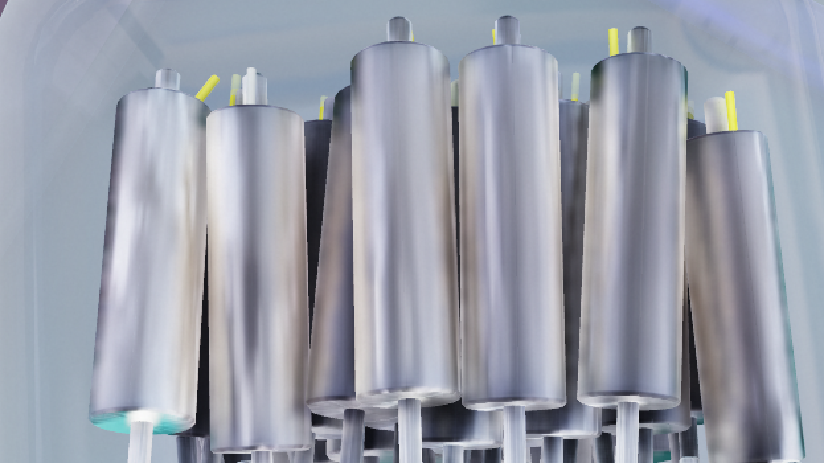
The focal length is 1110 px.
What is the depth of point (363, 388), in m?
0.148
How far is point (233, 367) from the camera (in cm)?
15.7
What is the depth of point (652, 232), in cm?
15.5
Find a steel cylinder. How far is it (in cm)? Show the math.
Position in the image: (390, 148)
Endpoints: (354, 309), (458, 306)
Span in the image = √((458 − 354)² + (309 − 306)²) = 104 px
Real span ≈ 1.4 cm
Depth = focal length × real span ÷ span in the image = 1110 × 1.4 ÷ 104 = 14.9 cm
